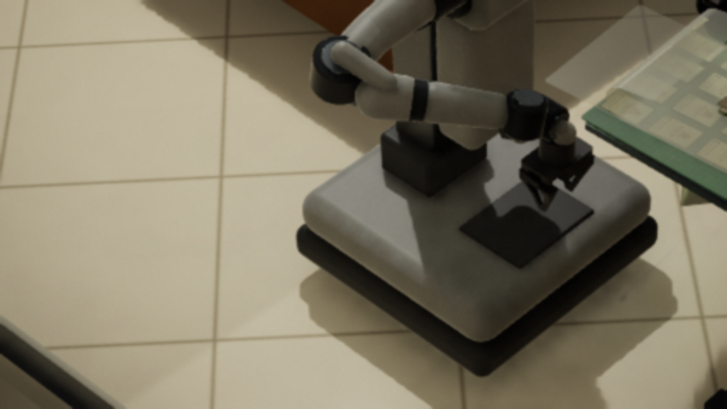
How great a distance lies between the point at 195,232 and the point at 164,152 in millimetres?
248

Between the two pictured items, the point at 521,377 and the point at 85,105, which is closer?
the point at 521,377

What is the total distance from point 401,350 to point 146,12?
116.3 centimetres

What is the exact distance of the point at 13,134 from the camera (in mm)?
4301

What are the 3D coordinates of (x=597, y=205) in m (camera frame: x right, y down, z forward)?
(0.420, 0.001, 3.775)

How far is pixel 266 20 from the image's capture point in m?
4.540

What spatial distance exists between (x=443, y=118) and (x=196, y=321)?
94.6cm

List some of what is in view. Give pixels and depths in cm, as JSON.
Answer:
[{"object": "clear laminating pouch", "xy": [642, 68], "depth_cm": 278.8}, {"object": "green cutting mat", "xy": [712, 181], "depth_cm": 270.0}]

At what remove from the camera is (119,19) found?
4.567m

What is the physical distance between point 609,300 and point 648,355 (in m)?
0.153

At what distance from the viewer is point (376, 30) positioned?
3.156 m

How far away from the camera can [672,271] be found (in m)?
3.927

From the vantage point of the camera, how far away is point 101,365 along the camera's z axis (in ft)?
12.522

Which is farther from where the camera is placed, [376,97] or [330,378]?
[330,378]

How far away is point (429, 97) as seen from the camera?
10.195ft

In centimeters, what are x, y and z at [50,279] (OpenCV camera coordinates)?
(-59.5, 14.2, 398.7)

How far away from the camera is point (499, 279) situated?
3.649m

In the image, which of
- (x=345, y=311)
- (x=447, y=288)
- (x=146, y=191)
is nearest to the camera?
(x=447, y=288)
